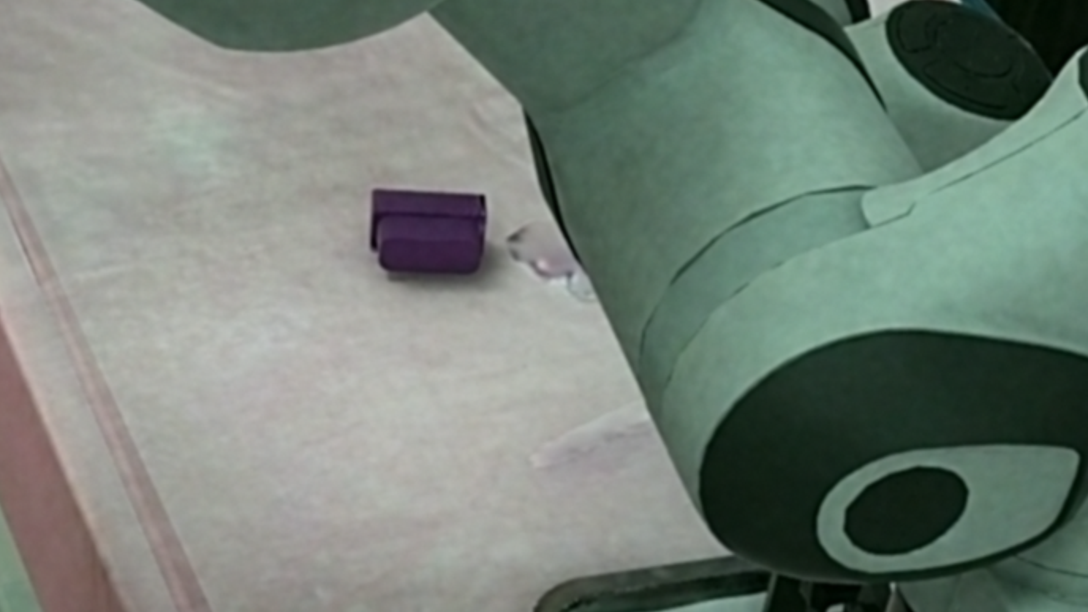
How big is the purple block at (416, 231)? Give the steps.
Real span ≈ 6.4 cm
Endpoints: (370, 229), (485, 235)
Apparent span = √((485 - 370)² + (235 - 229)²) = 115 px
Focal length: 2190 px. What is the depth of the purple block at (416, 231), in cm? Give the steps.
Depth = focal length × real span / apparent span = 2190 × 6.4 / 115 = 121.9 cm
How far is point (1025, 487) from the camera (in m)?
0.552
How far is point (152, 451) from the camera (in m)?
1.096
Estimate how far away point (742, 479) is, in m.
0.536
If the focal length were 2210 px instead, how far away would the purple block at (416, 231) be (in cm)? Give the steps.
Depth = focal length × real span / apparent span = 2210 × 6.4 / 115 = 123.0 cm
